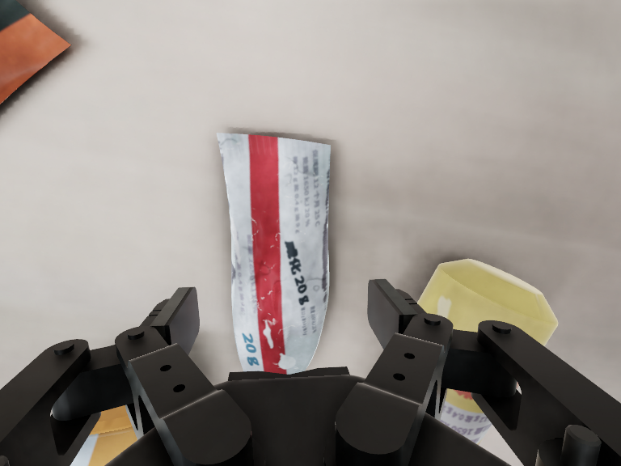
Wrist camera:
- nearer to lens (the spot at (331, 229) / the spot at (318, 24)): The spot at (318, 24).
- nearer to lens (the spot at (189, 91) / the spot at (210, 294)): The spot at (189, 91).
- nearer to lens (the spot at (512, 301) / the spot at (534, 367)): The spot at (534, 367).
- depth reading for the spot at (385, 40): 16.0 cm.
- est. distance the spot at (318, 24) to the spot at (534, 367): 15.7 cm.
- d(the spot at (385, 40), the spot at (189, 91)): 9.7 cm.
